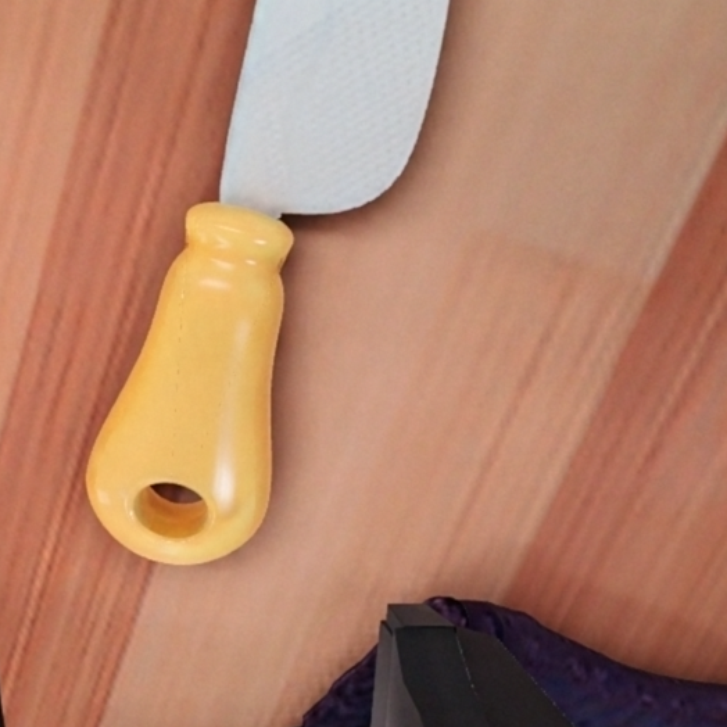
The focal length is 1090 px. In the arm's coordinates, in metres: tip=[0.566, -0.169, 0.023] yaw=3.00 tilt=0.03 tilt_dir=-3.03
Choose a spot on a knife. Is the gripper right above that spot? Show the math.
Knife: at (365, 117)
Going straight down, the gripper lands at: (189, 560)
Gap right in the picture ≈ 0.024 m
Gap up in the picture ≈ 0.063 m
Picture right, in the arm's axes = (cos(yaw), sin(yaw)) = (cos(3.00), sin(3.00)) = (-0.990, 0.141)
Picture up, in the arm's axes = (-sin(yaw), cos(yaw)) = (-0.141, -0.990)
Move = gap right × picture right + gap up × picture up = 0.024 × (-0.990, 0.141) + 0.063 × (-0.141, -0.990) = (-0.033, -0.059) m
New position = tip + move = (0.566, -0.169) + (-0.033, -0.059) = (0.533, -0.228) m
Distance to move = √((-0.033)² + (-0.059)²) = 0.068 m
Lined up (within 0.02 m)? 0.068 ≥ 0.02, so no
